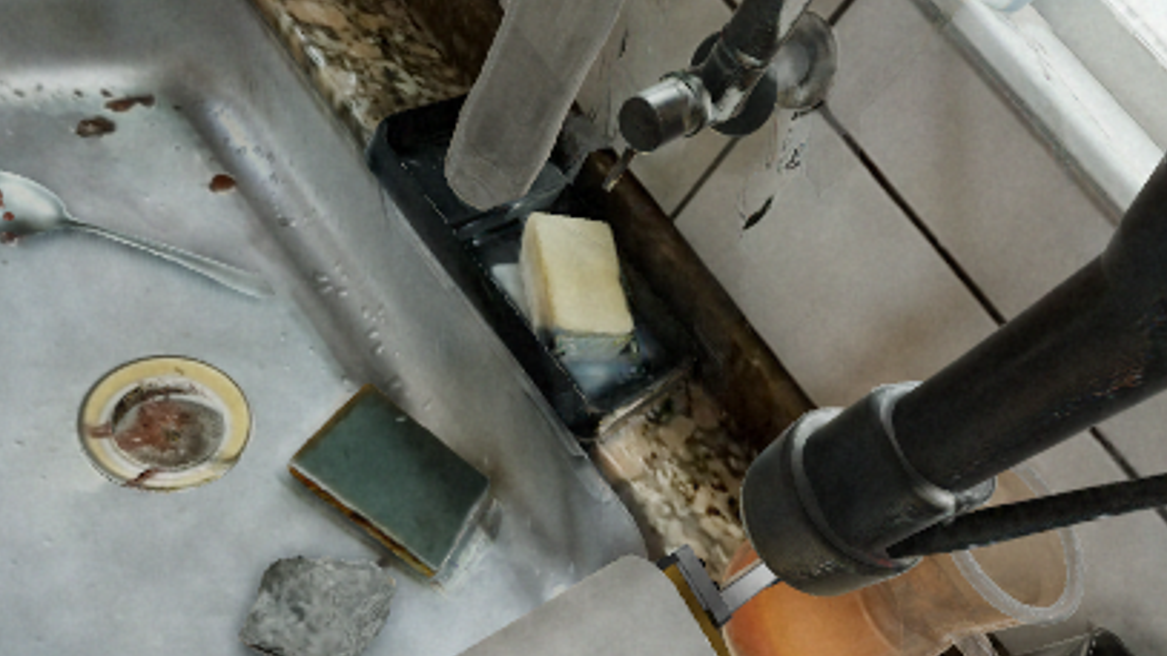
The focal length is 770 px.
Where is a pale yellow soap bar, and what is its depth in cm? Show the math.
Pixel: (572, 262)
Opposite edges: (560, 215), (590, 357)
Span in pixels = sqrt((590 - 560)^2 + (357 - 215)^2) = 145 px
True span ≈ 9.3 cm
Depth = focal length * true span / span in pixels = 770 * 9.3 / 145 = 49.4 cm
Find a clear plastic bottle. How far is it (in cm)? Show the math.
Pixel: (511, 127)
Opposite edges: (502, 21), (590, 64)
Span in pixels = sqrt((590 - 502)^2 + (64 - 21)^2) = 98 px
True span ≈ 5.1 cm
Depth = focal length * true span / span in pixels = 770 * 5.1 / 98 = 40.1 cm
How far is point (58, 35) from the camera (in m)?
0.522
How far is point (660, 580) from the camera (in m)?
0.228
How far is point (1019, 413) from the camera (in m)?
0.158
